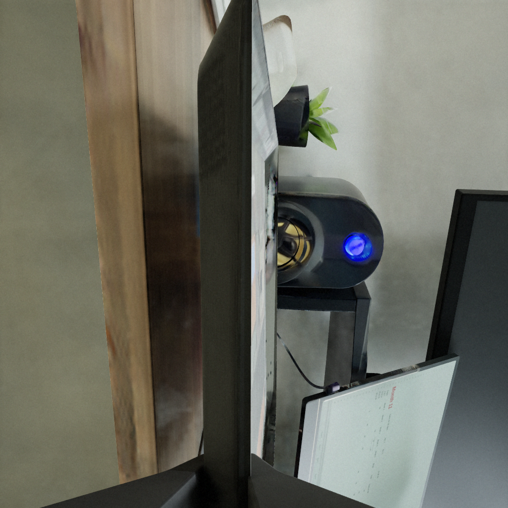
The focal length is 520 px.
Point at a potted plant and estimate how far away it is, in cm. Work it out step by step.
Position in the image: (297, 120)
Opposite edges: (305, 147), (308, 91)
Span in pixels = sqrt((308 - 305)**2 + (147 - 91)**2) = 56 px
Real span ~ 7.2 cm
Distance = focal length * real span / span in pixels = 520 * 7.2 / 56 = 66.9 cm
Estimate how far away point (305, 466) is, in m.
0.652
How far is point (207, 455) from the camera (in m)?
0.118
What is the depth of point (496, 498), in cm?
82.8
